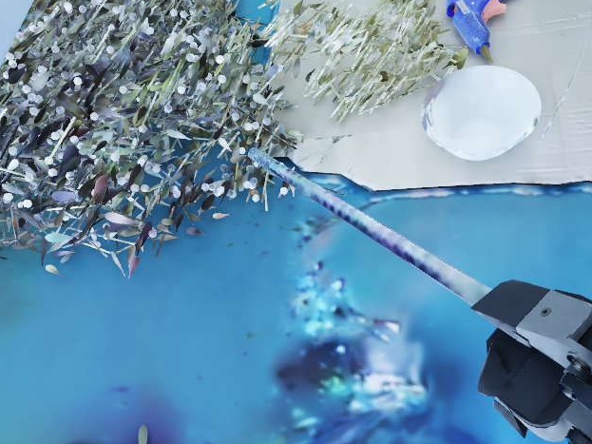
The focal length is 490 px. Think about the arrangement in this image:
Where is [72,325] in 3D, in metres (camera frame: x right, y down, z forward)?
(-0.278, 0.129, 0.616)

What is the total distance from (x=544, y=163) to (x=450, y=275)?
35.4 centimetres

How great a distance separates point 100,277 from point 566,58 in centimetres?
63.4

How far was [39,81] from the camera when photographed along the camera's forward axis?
0.57 metres

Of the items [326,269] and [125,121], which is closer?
[326,269]

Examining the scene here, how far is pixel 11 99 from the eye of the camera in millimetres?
652

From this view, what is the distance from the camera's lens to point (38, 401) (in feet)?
1.90

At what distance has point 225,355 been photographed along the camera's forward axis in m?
0.54

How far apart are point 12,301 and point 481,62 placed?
685 millimetres

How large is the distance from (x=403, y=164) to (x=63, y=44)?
49.7 centimetres

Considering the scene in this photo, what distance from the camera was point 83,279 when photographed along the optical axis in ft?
2.12

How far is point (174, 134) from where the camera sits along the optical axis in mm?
589

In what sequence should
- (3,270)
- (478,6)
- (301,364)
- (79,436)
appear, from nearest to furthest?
(301,364)
(79,436)
(478,6)
(3,270)

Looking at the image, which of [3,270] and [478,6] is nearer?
[478,6]

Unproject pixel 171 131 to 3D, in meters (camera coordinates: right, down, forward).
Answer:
(-0.148, -0.107, 0.586)

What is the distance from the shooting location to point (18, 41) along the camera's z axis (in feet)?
2.19

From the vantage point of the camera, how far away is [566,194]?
19.99 inches
